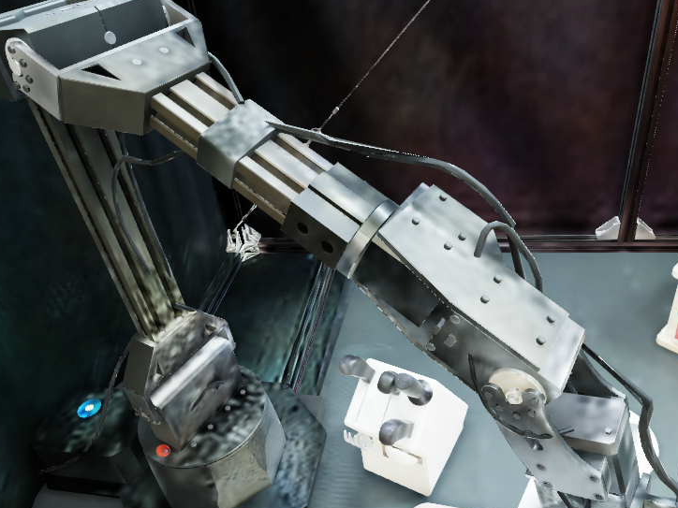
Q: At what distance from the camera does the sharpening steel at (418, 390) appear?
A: ~0.477m
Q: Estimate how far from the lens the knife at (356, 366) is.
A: ~0.494m
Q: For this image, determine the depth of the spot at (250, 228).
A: ~0.959m
